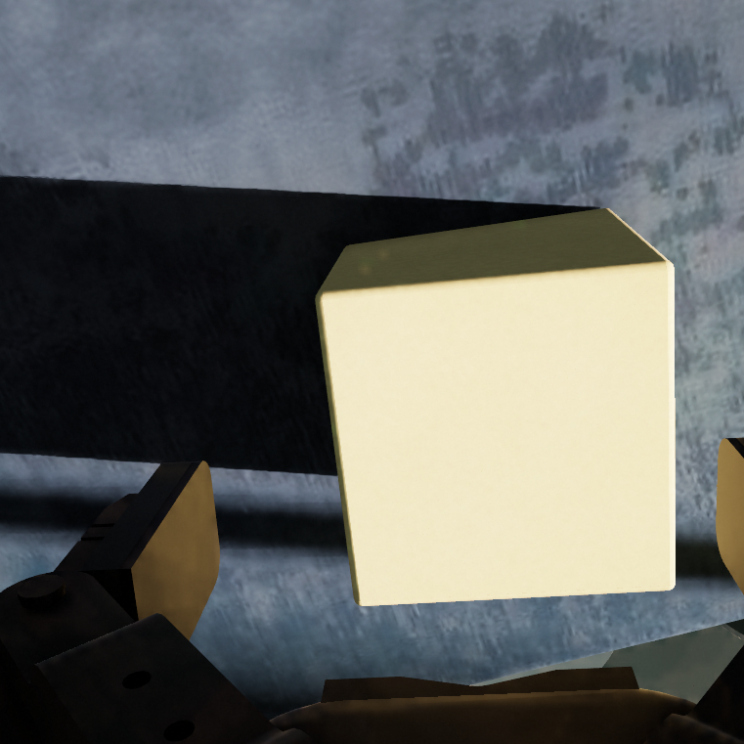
Q: In image space from the wrist cam, does the gripper go up or down toward the point at [451, 231]? Use a full sentence.
A: To point right at the point at [451, 231], the image-frame shift for the gripper is up.
Q: What's the spacing between the jaw tips and the yellow cube located at [560, 484]? Give it in mm. Use a full sentence.
A: From the fingertips, the distance to the yellow cube located at [560, 484] comes to 35 millimeters.
